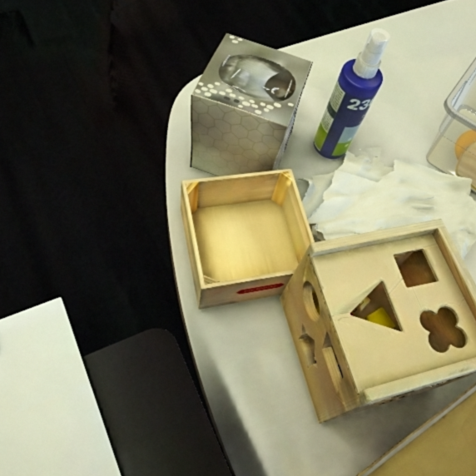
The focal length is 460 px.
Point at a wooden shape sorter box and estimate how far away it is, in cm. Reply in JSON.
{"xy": [421, 360], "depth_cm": 39.1}
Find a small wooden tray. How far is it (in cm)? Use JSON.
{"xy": [257, 230], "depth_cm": 57.3}
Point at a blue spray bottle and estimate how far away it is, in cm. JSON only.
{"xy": [334, 134], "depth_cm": 60.7}
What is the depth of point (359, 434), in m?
0.48
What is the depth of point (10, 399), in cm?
30.9
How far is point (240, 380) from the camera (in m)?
0.49
